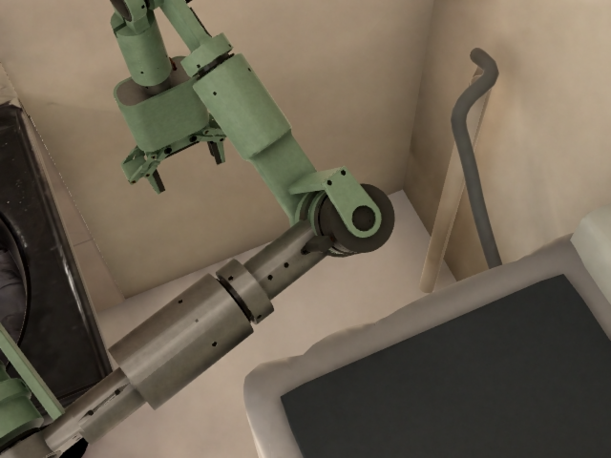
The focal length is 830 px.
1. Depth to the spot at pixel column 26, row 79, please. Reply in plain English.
Around 1.39 meters.
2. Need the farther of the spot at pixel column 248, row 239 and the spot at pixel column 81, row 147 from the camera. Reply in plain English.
The farther one is the spot at pixel column 248, row 239.
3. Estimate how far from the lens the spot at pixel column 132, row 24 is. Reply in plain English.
Approximately 0.84 meters.
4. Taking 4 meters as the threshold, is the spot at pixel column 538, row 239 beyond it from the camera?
no
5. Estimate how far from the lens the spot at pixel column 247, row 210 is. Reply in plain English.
It's roughly 2.06 meters from the lens.
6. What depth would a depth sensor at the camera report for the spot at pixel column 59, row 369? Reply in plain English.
Roughly 1.22 meters.
